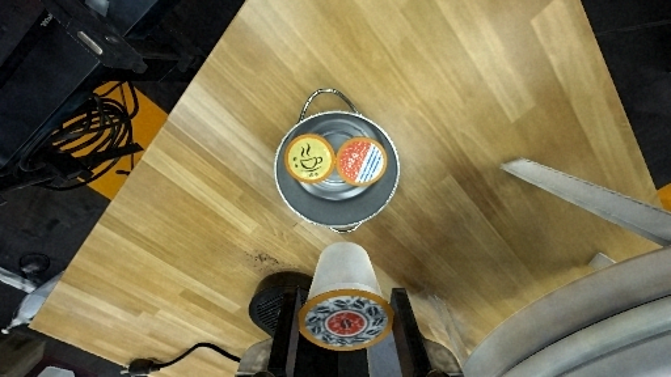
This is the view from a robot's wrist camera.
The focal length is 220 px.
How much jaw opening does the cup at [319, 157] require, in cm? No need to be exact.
5 cm wide.
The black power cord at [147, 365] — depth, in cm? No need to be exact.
Roughly 44 cm from the viewpoint.
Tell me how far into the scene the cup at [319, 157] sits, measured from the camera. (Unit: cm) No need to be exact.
I'd say 22 cm.
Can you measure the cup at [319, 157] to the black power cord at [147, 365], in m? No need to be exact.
That's roughly 0.57 m.
